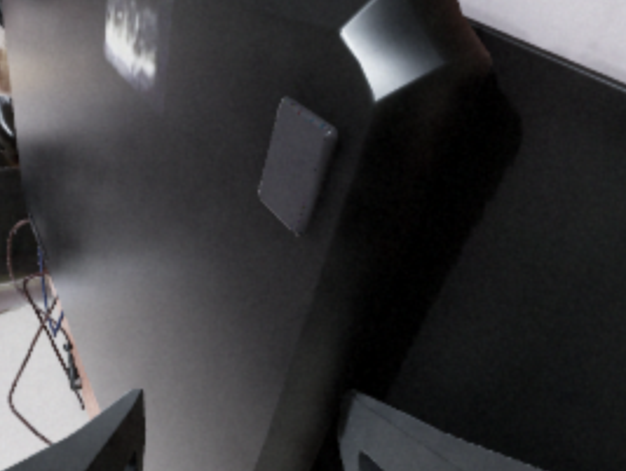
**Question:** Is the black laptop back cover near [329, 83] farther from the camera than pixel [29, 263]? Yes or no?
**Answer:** no

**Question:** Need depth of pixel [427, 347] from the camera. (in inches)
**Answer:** 3.9 in

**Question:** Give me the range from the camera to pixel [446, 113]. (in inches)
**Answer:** 2.9 in

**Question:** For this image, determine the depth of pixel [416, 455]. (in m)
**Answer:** 0.079 m

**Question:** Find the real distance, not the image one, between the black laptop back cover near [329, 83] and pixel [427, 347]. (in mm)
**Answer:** 54 mm

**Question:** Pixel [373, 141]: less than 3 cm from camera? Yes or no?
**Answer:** no

